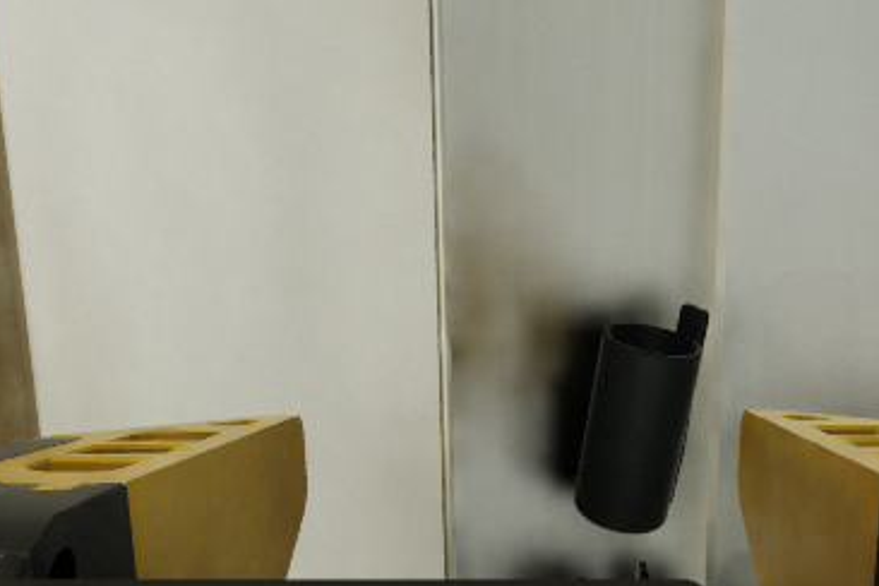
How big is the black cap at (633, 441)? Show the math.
Real size ≈ 3.4 cm
Endpoints: (616, 532), (655, 326)
Apparent size = √((655 - 616)² + (532 - 326)²) = 210 px
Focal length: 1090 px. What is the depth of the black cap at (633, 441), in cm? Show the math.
Depth = focal length × real size / apparent size = 1090 × 3.4 / 210 = 17.6 cm
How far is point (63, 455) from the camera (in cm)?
11.9
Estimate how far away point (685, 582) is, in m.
0.079
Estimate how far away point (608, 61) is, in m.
0.172
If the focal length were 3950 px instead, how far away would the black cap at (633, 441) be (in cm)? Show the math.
Depth = focal length × real size / apparent size = 3950 × 3.4 / 210 = 64.0 cm
